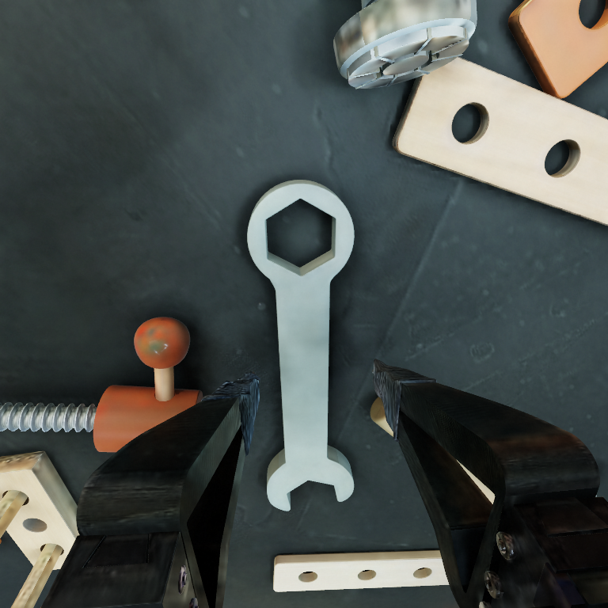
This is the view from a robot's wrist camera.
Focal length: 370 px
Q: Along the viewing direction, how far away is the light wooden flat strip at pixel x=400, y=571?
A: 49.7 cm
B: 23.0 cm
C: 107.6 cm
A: B
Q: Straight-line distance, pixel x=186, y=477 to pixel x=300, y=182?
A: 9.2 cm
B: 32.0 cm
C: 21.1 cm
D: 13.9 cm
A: A
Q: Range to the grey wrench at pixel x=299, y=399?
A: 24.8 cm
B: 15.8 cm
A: B
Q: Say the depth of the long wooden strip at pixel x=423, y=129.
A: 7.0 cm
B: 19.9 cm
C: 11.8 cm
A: C
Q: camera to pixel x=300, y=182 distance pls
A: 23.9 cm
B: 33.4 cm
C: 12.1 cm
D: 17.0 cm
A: C
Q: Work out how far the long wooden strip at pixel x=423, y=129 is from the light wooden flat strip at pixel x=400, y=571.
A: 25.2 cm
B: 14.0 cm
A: A
